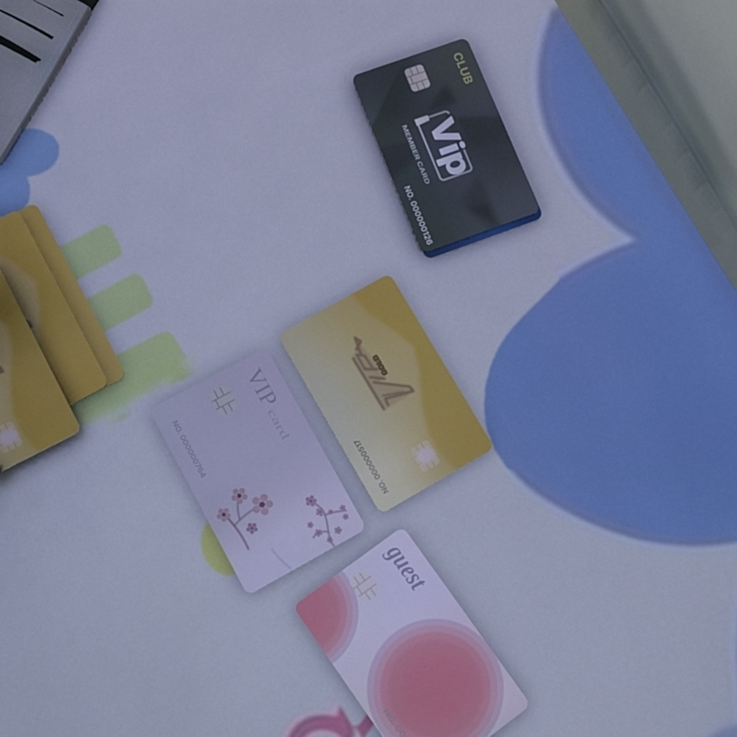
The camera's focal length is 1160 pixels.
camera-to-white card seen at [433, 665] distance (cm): 45.8
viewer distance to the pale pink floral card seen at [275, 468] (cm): 47.2
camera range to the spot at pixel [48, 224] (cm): 49.3
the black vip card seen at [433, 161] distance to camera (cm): 49.8
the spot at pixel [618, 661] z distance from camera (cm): 46.3
